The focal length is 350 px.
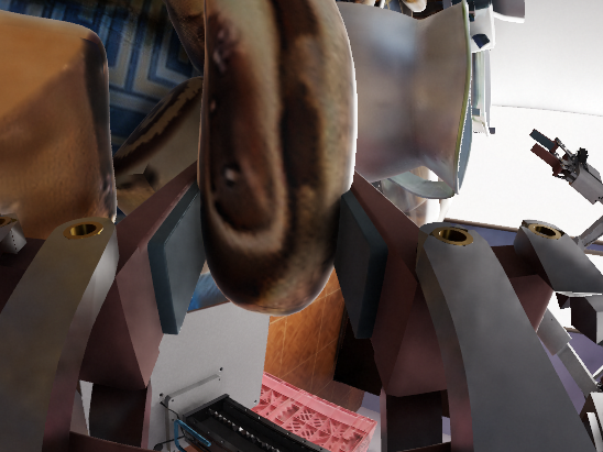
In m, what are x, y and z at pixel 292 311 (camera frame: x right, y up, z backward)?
(-0.002, -0.022, -0.087)

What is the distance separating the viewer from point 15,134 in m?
0.09

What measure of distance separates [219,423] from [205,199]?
80.0cm

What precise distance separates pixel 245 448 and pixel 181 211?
2.477 feet

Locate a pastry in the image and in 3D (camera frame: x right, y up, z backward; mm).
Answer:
(280, 51), at (-4, 37, -67)

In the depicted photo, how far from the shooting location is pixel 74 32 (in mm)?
106

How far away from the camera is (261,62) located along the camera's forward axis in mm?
66

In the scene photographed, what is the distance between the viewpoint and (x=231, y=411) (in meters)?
0.74

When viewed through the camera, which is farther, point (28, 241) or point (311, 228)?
point (311, 228)

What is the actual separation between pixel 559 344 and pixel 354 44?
2.825 feet

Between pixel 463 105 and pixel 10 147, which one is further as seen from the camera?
pixel 463 105

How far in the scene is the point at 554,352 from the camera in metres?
0.67

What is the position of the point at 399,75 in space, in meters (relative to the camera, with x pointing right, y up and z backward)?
(0.067, 0.098, -0.207)

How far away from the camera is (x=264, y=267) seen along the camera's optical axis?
0.07 metres

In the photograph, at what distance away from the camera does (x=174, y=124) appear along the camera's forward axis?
6.46 inches

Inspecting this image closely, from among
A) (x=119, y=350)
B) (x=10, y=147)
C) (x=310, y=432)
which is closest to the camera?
(x=119, y=350)

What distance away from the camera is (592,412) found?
36.6 cm

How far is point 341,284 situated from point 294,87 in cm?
4.4
